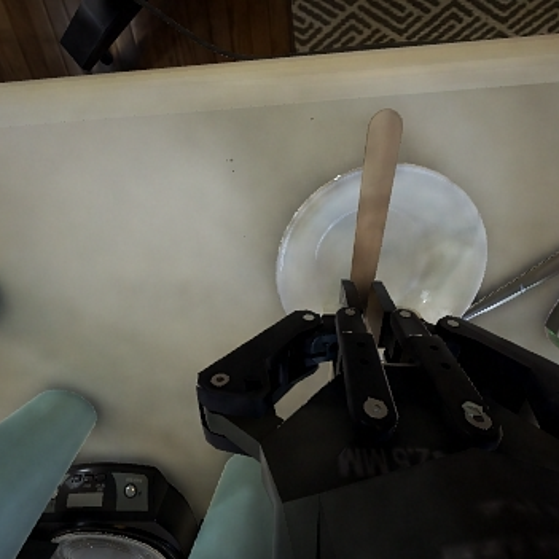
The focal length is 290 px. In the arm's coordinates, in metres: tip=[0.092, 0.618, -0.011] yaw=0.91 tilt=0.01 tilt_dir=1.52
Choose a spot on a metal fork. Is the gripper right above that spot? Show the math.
Metal fork: pixel (537, 273)
Where the gripper would land: (347, 264)
Gap right in the image: about 0.140 m
Gap up in the image: about 0.000 m
Image right, in the arm's axes = (cos(yaw), sin(yaw)) = (cos(0.91), sin(0.91)) = (0.614, 0.790)
Image up, in the arm's axes = (-sin(yaw), cos(yaw)) = (-0.790, 0.614)
Move = gap right * image right + gap up * image up = 0.140 * (0.614, 0.790) + 0.000 * (-0.790, 0.614) = (0.086, 0.111) m
Target = tip + move = (0.092, 0.618) + (0.086, 0.111) = (0.178, 0.729) m
Distance to move = sqrt(0.086^2 + 0.111^2) = 0.140 m
Lined up (within 0.02 m)? 0.140 >= 0.02, so no
